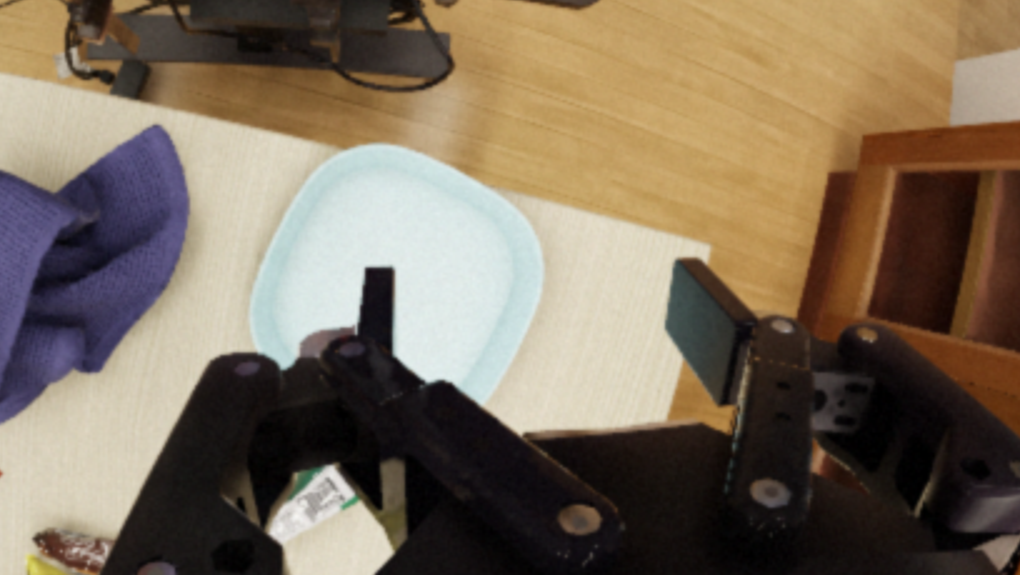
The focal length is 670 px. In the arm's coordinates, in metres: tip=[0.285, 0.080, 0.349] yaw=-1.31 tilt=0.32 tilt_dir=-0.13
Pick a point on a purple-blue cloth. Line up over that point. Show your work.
Purple-blue cloth: at (3, 258)
Going straight down, the gripper lands at: (399, 225)
Error right in the image ≈ -0.255 m
Error up in the image ≈ -0.008 m
Image right, in the arm's axes = (cos(yaw), sin(yaw)) = (cos(-1.31), sin(-1.31)) = (0.258, -0.966)
Image up, in the arm's axes = (-sin(yaw), cos(yaw)) = (0.966, 0.258)
Move = error right * image right + error up * image up = -0.255 * (0.258, -0.966) + (-0.008) * (0.966, 0.258) = (-0.074, 0.244) m
New position = tip + move = (0.285, 0.080) + (-0.074, 0.244) = (0.211, 0.324) m
Length of the move = sqrt((-0.074)^2 + 0.244^2) = 0.255 m
Lined up to begin with (within 0.02 m)? 0.255 >= 0.02, so no
